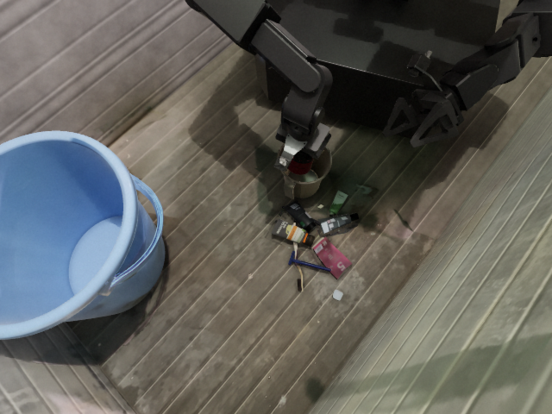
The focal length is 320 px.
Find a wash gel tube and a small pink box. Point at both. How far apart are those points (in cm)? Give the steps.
Wash gel tube: at (280, 228), depth: about 89.3 cm
Small pink box: at (333, 260), depth: about 87.5 cm
Gap across the image: about 16.7 cm
Depth gap = 89.3 - 87.5 = 1.8 cm
Distance = sqrt(gap across the image^2 + depth gap^2) = sqrt(16.7^2 + 1.8^2) = 16.8 cm
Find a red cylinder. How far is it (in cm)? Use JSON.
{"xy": [298, 169], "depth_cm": 81.4}
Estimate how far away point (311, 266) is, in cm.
86.8
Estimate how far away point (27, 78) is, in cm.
73.2
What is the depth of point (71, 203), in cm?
83.4
